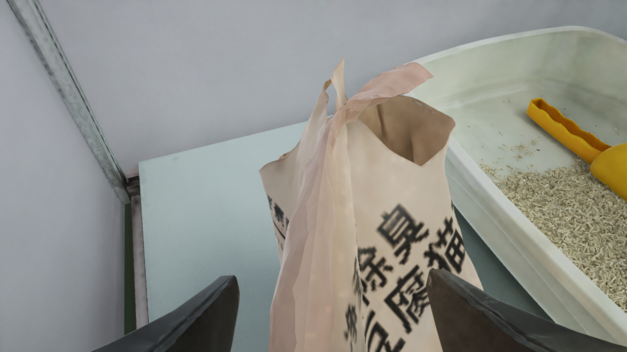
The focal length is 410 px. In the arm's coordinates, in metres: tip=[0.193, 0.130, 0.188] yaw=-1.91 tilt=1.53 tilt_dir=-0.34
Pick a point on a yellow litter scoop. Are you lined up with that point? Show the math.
Yellow litter scoop: at (607, 160)
Going straight down, the gripper lands: below the image
Error right in the image ≈ 0.310 m
Error up in the image ≈ 0.251 m
Image right, in the arm's axes = (cos(yaw), sin(yaw)) = (cos(-1.91), sin(-1.91)) = (-0.333, -0.943)
Image up, in the arm's axes = (-sin(yaw), cos(yaw)) = (0.943, -0.333)
Move = error right * image right + error up * image up = 0.310 * (-0.333, -0.943) + 0.251 * (0.943, -0.333) = (0.133, -0.376) m
Target = tip + move = (0.193, 0.130) + (0.133, -0.376) = (0.326, -0.246) m
Distance to move = sqrt(0.133^2 + (-0.376)^2) = 0.399 m
Lined up (within 0.02 m)? 0.399 >= 0.02, so no
